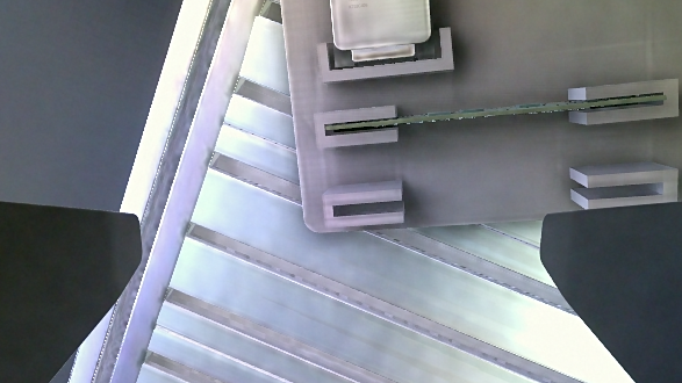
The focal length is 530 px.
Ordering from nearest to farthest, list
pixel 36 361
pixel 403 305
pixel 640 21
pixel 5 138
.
pixel 36 361
pixel 640 21
pixel 403 305
pixel 5 138

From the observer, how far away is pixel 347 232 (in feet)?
0.881

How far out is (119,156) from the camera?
3.812 feet

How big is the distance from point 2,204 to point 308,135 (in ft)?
0.615

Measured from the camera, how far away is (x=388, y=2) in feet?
0.735

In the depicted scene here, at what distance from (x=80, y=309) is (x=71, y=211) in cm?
1.7

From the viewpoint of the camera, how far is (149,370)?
0.972 feet

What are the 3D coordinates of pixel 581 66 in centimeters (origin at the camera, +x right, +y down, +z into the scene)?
(10.7, -5.6, 23.4)

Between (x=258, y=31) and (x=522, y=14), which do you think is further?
(x=258, y=31)

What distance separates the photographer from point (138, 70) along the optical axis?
1.123m

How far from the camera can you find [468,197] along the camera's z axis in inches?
9.85

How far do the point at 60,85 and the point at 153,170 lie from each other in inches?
40.91

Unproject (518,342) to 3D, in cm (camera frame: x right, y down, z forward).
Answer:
(9.0, 7.7, 26.8)

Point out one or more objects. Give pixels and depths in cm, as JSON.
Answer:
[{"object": "green memory module", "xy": [505, 110], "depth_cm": 21.2}]

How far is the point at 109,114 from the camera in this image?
114.8 centimetres

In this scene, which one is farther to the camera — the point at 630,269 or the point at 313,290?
the point at 313,290

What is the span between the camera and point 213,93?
264mm
